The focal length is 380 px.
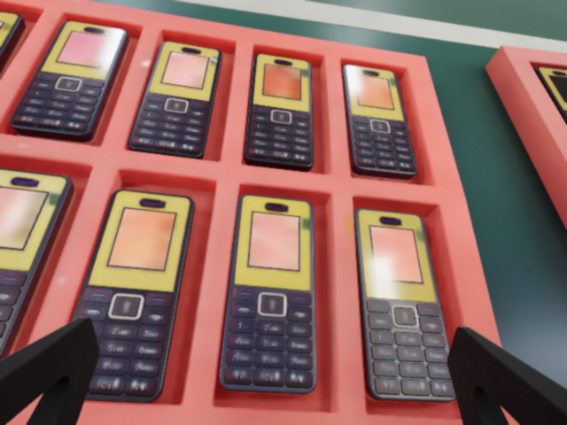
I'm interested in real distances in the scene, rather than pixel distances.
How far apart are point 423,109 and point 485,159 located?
0.08 meters

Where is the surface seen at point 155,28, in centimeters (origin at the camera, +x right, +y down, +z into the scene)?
(-10.4, -14.9, 31.1)

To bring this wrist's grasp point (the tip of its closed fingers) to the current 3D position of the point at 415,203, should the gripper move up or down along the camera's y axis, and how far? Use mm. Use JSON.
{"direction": "up", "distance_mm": 42}

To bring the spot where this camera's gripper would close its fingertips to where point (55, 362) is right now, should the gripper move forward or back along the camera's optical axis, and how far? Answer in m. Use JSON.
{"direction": "back", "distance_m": 0.019}

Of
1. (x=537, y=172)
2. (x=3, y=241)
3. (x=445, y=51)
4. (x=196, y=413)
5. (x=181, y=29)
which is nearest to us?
(x=196, y=413)

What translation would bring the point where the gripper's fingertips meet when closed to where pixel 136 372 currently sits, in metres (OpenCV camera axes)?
(-0.066, 0.039, 0.072)

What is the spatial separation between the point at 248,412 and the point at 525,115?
0.35 meters

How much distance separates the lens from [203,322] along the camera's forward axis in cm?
19.6

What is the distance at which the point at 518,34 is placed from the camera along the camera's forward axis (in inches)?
18.33

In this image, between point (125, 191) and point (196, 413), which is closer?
point (196, 413)

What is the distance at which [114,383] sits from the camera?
17.5 centimetres

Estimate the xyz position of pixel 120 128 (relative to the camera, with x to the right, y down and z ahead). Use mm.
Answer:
(-107, -55, 251)

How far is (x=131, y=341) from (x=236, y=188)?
0.11 meters

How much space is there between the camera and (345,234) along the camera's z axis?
237 millimetres

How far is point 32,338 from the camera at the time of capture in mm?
179

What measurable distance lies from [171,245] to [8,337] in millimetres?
85

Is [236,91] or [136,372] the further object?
[236,91]

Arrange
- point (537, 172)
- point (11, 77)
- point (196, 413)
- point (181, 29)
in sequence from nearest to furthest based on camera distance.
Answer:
point (196, 413) → point (11, 77) → point (181, 29) → point (537, 172)

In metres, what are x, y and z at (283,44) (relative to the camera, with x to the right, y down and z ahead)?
(0.000, -0.144, 0.327)

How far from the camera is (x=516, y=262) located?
0.28 m

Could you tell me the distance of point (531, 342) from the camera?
0.825ft

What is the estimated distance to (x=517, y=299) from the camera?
267mm

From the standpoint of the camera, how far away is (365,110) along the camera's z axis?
0.985 feet

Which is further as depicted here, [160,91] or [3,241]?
[160,91]

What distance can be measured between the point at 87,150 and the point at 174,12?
0.670 feet

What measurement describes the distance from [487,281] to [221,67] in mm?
264

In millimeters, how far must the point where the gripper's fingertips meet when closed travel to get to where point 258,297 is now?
101
